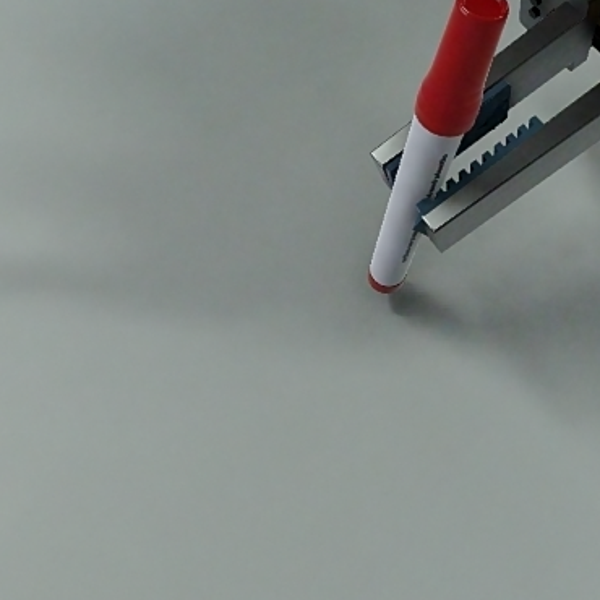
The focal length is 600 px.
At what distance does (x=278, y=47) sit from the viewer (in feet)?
0.89

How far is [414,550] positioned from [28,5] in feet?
0.90

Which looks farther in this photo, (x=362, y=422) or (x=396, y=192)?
(x=362, y=422)

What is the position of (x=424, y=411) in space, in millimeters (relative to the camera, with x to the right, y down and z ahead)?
(44, 37, 210)

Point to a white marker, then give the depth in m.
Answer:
(428, 159), 0.134 m

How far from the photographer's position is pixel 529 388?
0.699 ft

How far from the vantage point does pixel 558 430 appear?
0.21 m

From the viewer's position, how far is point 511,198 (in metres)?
0.16

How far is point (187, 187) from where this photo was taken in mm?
241

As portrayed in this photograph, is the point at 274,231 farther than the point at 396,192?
Yes

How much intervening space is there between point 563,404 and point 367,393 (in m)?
0.07

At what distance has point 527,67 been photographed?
0.494ft

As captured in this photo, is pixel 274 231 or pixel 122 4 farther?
pixel 122 4

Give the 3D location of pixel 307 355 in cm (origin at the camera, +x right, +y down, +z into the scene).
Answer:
(0.4, 1.8, 21.7)

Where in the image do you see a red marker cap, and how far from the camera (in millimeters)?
(462, 41), 101 millimeters

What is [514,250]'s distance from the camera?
0.764 ft

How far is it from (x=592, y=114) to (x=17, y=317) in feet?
0.63

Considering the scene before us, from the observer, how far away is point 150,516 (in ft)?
0.66

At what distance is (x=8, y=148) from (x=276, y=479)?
0.16 metres
